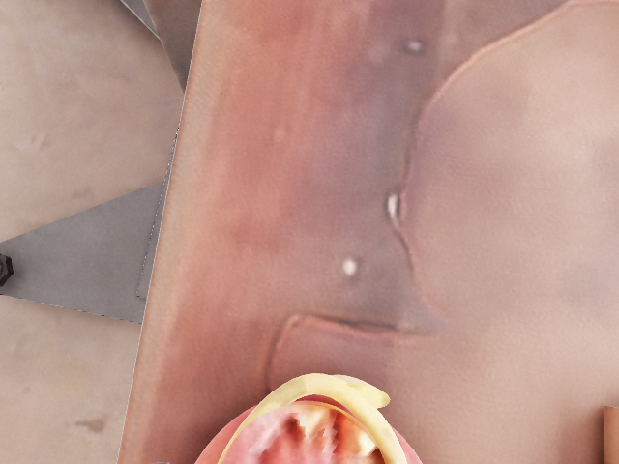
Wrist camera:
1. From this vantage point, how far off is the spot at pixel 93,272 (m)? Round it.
About 0.90 meters.
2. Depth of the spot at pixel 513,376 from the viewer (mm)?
The spot at pixel 513,376 sits about 169 millimeters away.
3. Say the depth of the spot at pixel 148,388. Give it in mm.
Approximately 165 millimeters.
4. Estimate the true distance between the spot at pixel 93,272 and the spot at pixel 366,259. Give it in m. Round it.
0.84 meters or so.
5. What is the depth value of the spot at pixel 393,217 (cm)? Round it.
Depth: 18 centimeters.
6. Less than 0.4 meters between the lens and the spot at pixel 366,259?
Yes.
